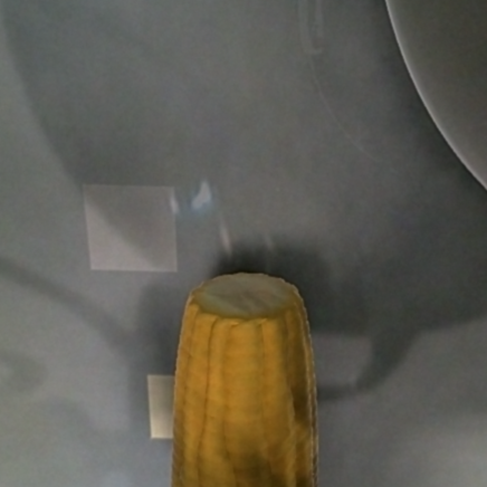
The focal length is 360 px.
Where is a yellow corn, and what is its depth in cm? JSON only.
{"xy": [218, 394], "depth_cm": 10.1}
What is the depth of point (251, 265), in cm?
14.1
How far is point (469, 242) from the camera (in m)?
0.137
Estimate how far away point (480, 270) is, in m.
0.140
